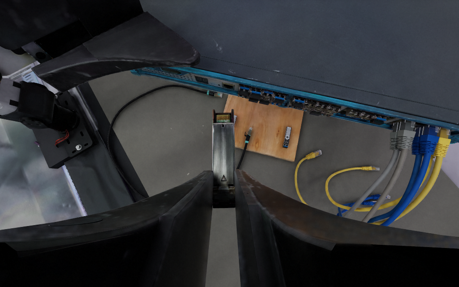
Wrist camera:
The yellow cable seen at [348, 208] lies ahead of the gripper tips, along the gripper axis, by 9 centimeters.
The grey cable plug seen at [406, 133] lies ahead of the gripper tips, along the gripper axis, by 10 centimeters.
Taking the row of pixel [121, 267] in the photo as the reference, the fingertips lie above it.
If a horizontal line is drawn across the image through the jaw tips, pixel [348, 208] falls below it.
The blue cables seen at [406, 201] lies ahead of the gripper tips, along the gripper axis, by 5 centimeters.
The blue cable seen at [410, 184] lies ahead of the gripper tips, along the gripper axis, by 7 centimeters.
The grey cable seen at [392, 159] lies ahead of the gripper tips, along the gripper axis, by 9 centimeters.
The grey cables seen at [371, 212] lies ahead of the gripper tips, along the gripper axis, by 5 centimeters.
